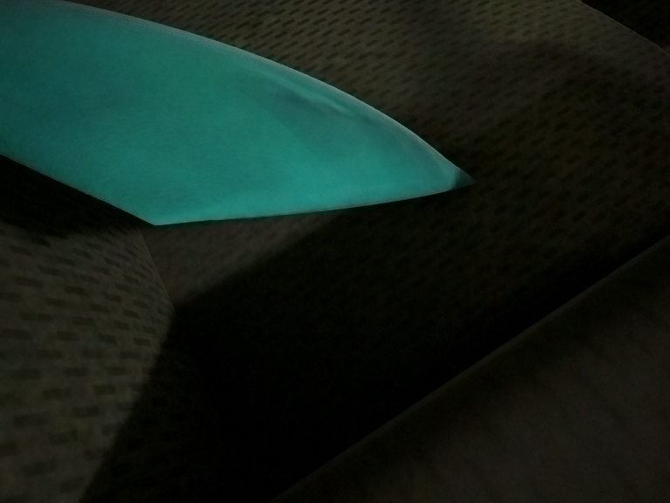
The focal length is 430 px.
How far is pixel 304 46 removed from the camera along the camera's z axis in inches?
15.41

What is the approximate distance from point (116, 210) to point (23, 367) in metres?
0.161

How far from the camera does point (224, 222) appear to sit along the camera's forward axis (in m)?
0.334

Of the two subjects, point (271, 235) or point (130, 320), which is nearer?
point (130, 320)

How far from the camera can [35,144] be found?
0.371ft

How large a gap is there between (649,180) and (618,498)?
1.017 feet

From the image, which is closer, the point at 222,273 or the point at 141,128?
the point at 141,128

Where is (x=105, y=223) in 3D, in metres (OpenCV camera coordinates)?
(-0.150, -0.019, 0.283)

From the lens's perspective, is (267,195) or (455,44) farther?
(455,44)

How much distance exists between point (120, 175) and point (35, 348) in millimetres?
117

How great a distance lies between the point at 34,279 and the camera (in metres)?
0.201

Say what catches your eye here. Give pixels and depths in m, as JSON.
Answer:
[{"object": "teal cushion", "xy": [154, 90], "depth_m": 0.140}]

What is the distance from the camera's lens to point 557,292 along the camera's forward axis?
32.6cm

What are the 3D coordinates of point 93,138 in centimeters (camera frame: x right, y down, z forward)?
(-6.5, -3.0, 11.6)

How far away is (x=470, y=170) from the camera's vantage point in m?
0.332

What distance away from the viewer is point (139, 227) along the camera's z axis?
346 millimetres

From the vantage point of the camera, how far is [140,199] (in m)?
0.108

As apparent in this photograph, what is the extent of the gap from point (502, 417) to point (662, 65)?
405 millimetres
